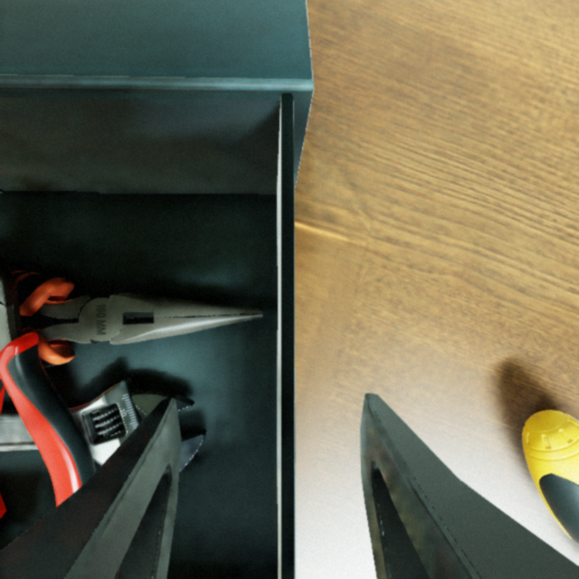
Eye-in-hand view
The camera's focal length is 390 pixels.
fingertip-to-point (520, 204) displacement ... 0.11 m right; 0.03 m up; 0.10 m forward
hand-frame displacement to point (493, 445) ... 0.10 m right; 0.07 m down; 0.04 m forward
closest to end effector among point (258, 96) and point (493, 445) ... point (258, 96)
